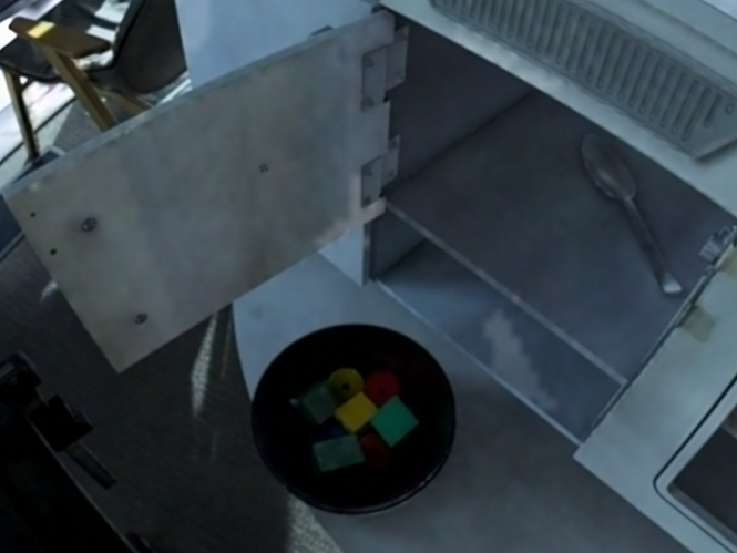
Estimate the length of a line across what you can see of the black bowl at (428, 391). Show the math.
Real size ≈ 16.8 cm
Edges: (283, 485), (423, 346)
Size in the image = √((423 - 283)² + (485 - 346)²) = 197 px
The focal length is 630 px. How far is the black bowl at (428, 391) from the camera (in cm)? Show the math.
Depth = focal length × real size / size in the image = 630 × 16.8 / 197 = 53.7 cm
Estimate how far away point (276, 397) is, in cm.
54.0
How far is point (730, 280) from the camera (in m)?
0.290
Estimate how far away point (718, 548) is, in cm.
43.6
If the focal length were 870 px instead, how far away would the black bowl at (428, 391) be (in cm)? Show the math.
Depth = focal length × real size / size in the image = 870 × 16.8 / 197 = 74.2 cm
